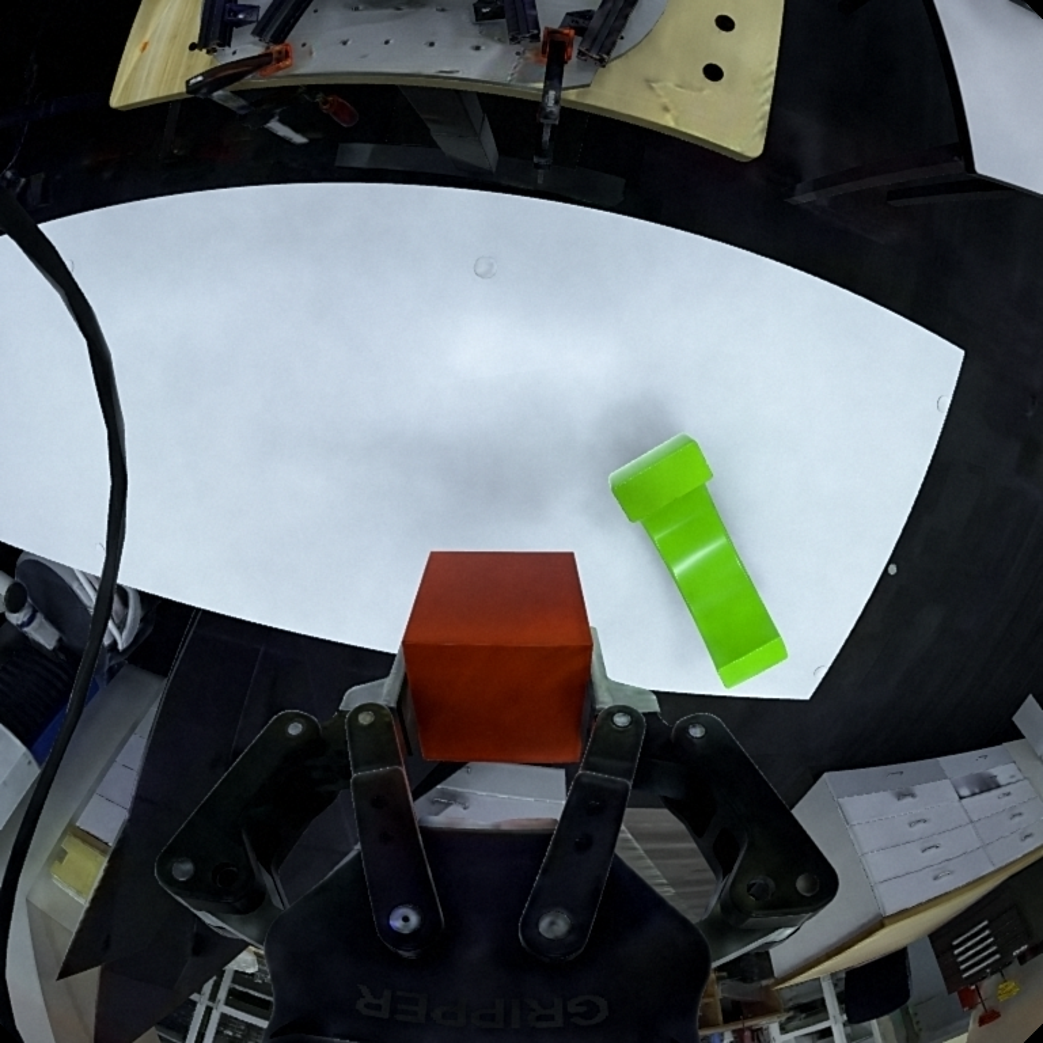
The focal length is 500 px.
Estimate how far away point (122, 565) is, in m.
0.32
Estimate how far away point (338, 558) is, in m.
0.30
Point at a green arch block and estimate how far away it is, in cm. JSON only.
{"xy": [651, 492], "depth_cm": 19.9}
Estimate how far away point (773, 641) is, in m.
0.24
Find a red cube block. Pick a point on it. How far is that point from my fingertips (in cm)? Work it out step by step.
Where the fingertips would meet: pixel (500, 643), depth ≈ 16.3 cm
Red cube block: pixel (495, 644), depth ≈ 12.6 cm
Forward = object depth - fingertip depth = 12.6 - 16.3 = -3.7 cm
Right of the fingertips ≈ 0.0 cm
Down from the fingertips ≈ -0.9 cm
Total distance = √(forward² + right² + down²) = √((-3.7)² + 0.0² + (-0.9)²) = 3.8 cm
